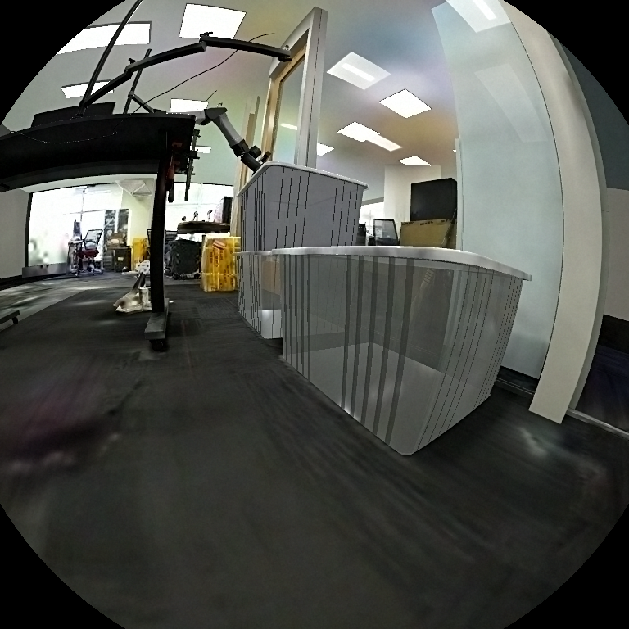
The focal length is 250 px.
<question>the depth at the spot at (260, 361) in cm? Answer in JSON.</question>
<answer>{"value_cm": 70.0}</answer>
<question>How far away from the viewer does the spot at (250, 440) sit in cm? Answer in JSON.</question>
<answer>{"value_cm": 37.3}</answer>
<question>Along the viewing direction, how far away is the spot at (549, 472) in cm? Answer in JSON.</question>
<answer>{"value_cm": 23.4}</answer>
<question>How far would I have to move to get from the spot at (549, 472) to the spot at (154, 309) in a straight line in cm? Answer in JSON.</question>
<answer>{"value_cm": 123.6}</answer>
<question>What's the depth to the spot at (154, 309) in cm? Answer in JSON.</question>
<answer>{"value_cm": 85.6}</answer>
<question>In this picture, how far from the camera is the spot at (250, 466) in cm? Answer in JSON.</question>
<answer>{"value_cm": 31.4}</answer>
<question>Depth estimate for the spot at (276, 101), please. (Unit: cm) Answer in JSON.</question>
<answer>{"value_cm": 189.3}</answer>
